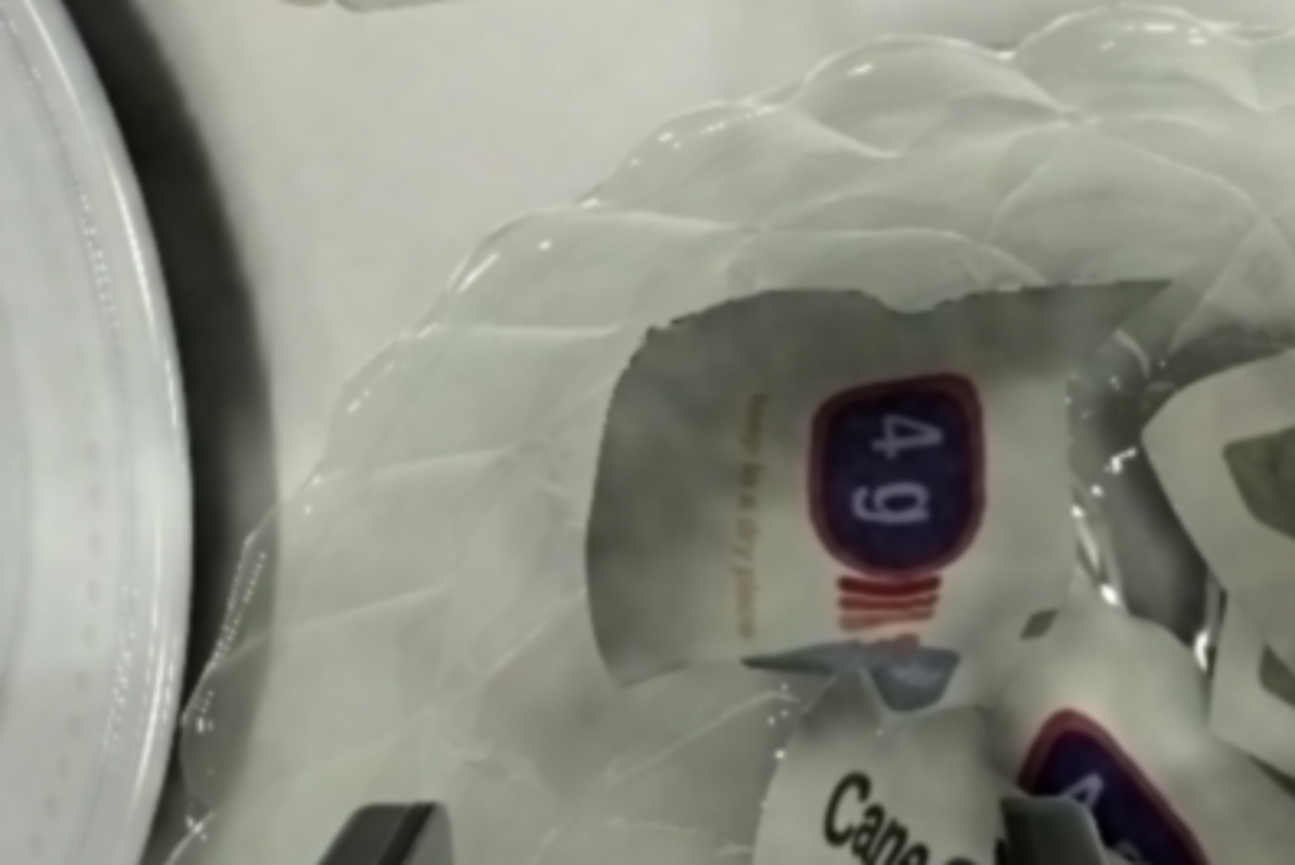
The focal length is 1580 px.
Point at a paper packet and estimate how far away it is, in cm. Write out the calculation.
Location: (764, 416)
Edges: (591, 507), (1073, 507)
Size in the image = 1073 − 591 = 482 px
Real size ≈ 3.7 cm
Depth = focal length × real size ÷ size in the image = 1580 × 3.7 ÷ 482 = 12.1 cm
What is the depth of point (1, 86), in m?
0.159
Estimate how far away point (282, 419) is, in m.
0.165
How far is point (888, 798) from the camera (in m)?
0.131
